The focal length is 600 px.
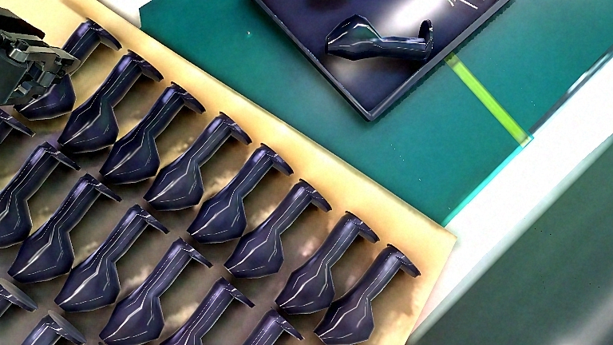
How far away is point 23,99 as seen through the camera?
0.35 meters

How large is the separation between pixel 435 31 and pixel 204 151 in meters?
0.23

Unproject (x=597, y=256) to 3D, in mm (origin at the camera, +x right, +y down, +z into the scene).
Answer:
(249, 72, 513)

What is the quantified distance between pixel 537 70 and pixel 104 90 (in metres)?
0.37

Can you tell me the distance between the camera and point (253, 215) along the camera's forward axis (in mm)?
470

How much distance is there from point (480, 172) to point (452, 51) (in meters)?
0.11

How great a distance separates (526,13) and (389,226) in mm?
243

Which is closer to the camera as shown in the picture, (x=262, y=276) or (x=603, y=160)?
(x=262, y=276)

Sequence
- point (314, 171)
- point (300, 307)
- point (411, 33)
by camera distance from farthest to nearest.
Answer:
point (411, 33)
point (314, 171)
point (300, 307)

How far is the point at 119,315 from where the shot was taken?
1.361 feet

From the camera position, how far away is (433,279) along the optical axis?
1.575 ft

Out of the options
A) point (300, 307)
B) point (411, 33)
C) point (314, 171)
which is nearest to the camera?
point (300, 307)

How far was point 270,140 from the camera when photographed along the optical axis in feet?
1.59

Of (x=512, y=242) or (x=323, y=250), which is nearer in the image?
(x=323, y=250)

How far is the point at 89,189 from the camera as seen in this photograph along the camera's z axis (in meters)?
0.43

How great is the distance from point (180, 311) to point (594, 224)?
1.167 feet

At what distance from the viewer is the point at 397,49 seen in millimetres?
496

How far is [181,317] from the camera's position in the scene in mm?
445

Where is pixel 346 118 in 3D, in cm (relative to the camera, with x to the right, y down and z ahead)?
(3.3, -4.5, 50.3)

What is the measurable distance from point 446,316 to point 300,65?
0.24 metres

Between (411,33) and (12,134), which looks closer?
(12,134)

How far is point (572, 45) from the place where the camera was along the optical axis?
1.811 feet

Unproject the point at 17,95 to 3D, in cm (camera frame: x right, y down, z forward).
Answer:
(-16.6, -4.4, 34.5)
